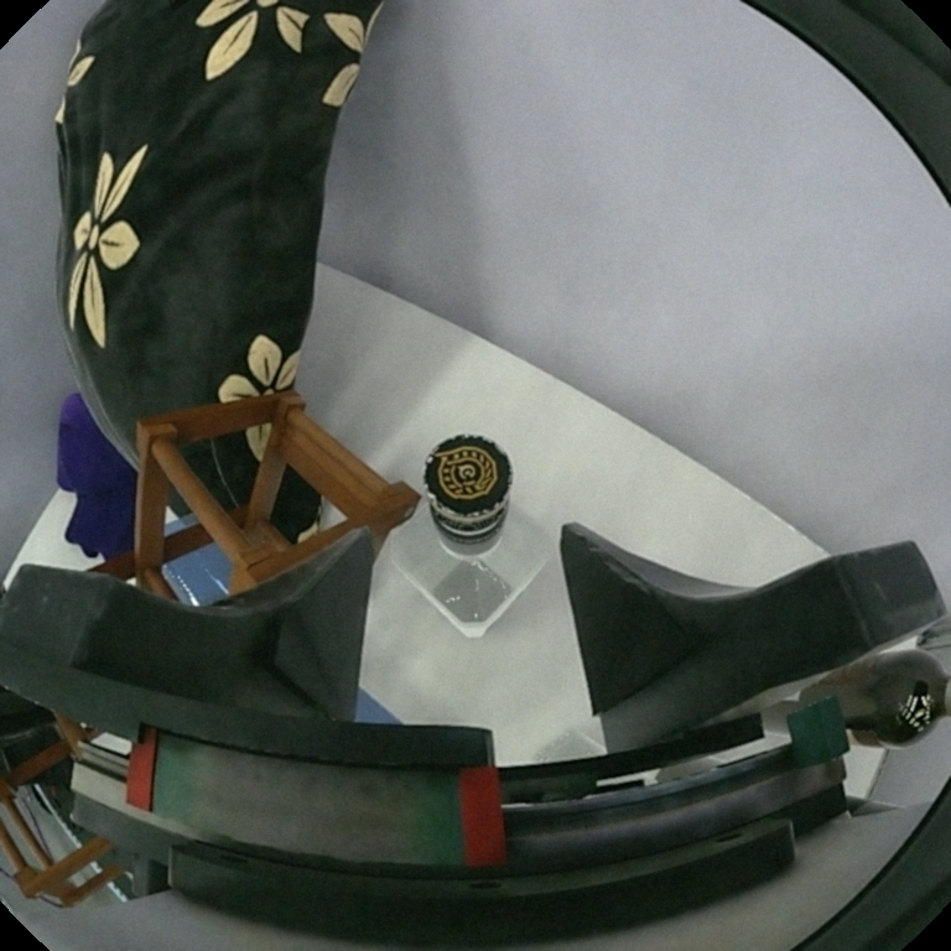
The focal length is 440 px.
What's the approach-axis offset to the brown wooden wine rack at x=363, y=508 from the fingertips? About 8.3 centimetres along the axis.
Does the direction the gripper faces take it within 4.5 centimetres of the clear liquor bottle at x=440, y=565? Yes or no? no
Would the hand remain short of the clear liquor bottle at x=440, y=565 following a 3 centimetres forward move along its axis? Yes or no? no
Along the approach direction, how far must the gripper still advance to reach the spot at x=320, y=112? 23.4 centimetres forward.
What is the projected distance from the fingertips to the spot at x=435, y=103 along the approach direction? Approx. 35.8 centimetres.
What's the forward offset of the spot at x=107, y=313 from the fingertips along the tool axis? 16.1 centimetres forward.
